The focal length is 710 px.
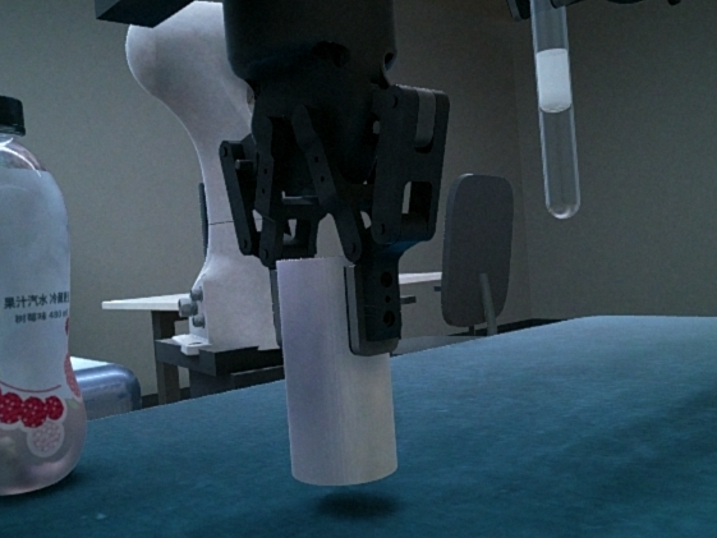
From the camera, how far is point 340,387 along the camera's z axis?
0.971ft

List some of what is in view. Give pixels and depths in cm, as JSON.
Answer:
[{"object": "cardboard tube", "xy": [326, 437], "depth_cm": 29.7}, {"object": "transparent tube", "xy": [561, 93], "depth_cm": 42.7}]

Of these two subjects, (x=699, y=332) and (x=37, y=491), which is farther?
(x=699, y=332)

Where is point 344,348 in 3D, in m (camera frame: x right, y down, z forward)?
(-0.006, 0.033, 0.296)

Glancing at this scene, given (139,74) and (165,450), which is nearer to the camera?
(165,450)

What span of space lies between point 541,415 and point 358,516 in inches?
7.39

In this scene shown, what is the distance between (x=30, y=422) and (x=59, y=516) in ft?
0.188

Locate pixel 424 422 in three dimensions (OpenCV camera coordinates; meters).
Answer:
(0.043, 0.099, 0.459)

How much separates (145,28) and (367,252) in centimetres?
56.6

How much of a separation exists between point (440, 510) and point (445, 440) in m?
0.111

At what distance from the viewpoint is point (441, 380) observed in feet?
1.973

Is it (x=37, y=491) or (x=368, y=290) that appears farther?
(x=37, y=491)

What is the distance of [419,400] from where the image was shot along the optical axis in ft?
1.729

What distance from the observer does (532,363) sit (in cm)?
64.6

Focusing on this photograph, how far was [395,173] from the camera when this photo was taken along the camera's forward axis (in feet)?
0.863

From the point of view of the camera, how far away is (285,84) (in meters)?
0.313

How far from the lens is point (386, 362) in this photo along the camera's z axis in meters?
0.309

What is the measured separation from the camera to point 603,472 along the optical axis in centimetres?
33.4
